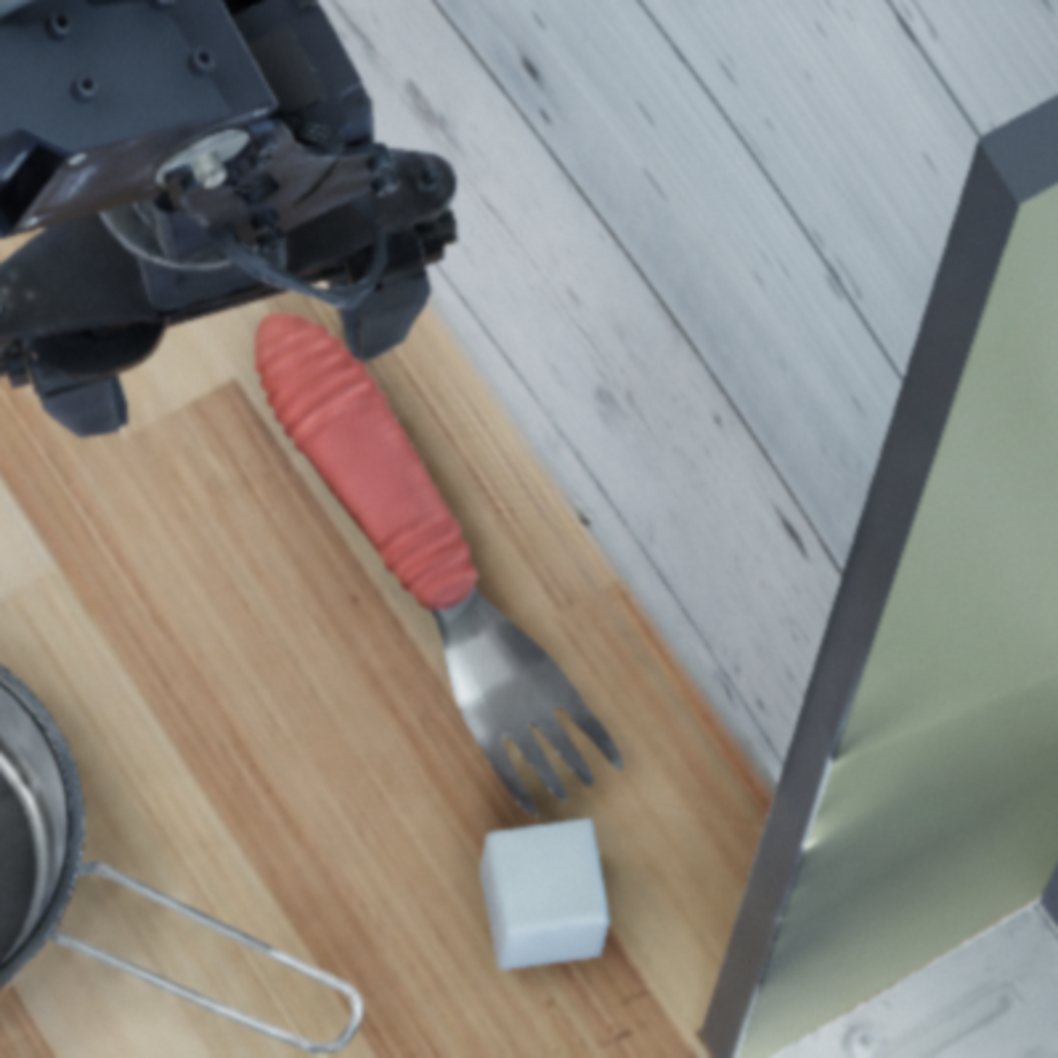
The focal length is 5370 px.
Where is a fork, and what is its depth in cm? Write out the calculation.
Pixel: (359, 478)
Edges: (265, 318), (534, 726)
Apparent span = sqrt((534 - 265)^2 + (726 - 318)^2) = 489 px
Real span ≈ 11.5 cm
Depth = focal length * real span / apparent span = 5370 * 11.5 / 489 = 126.3 cm
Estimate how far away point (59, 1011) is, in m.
1.179
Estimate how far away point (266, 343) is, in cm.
123.8
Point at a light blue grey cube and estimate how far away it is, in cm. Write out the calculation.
Pixel: (568, 892)
Edges: (534, 824), (554, 962)
Apparent span = sqrt((554 - 534)^2 + (962 - 824)^2) = 139 px
Real span ≈ 3.2 cm
Depth = focal length * real span / apparent span = 5370 * 3.2 / 139 = 123.6 cm
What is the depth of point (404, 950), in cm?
118.8
